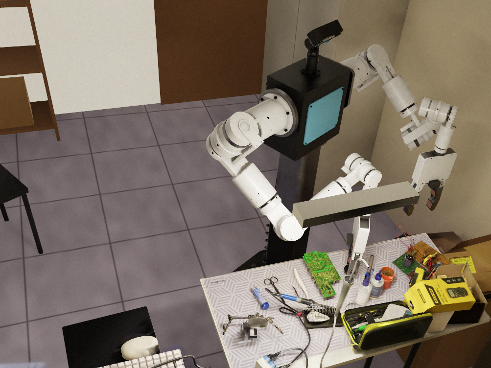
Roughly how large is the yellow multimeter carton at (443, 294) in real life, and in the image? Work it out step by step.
True size ≈ 23.2 cm
Edge pixels: (405, 299), (471, 292)
Size in pixels = √((471 − 405)² + (299 − 292)²) = 66 px
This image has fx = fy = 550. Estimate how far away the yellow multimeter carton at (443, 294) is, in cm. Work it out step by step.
Distance from the camera = focal length × true size ÷ size in pixels = 550 × 23.2 ÷ 66 = 193.3 cm
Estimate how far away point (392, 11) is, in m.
3.061
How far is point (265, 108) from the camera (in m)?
1.847
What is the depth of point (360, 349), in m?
1.923
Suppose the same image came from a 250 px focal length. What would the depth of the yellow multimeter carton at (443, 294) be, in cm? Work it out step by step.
Distance from the camera = focal length × true size ÷ size in pixels = 250 × 23.2 ÷ 66 = 87.9 cm
